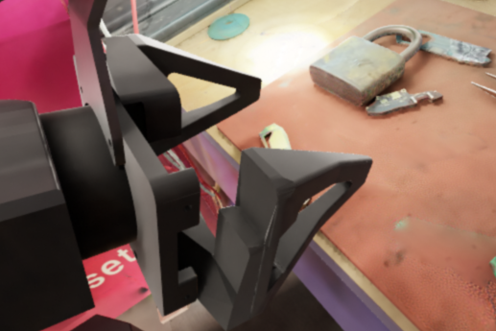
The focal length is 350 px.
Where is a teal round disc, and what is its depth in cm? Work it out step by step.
Location: (228, 26)
Edge pixels: (209, 36), (248, 17)
Apparent size = sqrt((248 - 209)**2 + (36 - 17)**2) = 43 px
Physical size ~ 4.2 cm
Depth = focal length * physical size / apparent size = 350 * 4.2 / 43 = 34.2 cm
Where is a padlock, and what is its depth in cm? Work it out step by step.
Location: (368, 68)
Edge pixels: (328, 91), (416, 30)
Apparent size = sqrt((416 - 328)**2 + (91 - 30)**2) = 107 px
Physical size ~ 7.2 cm
Depth = focal length * physical size / apparent size = 350 * 7.2 / 107 = 23.6 cm
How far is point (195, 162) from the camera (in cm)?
73.5
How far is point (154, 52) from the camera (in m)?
0.171
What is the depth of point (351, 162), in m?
0.139
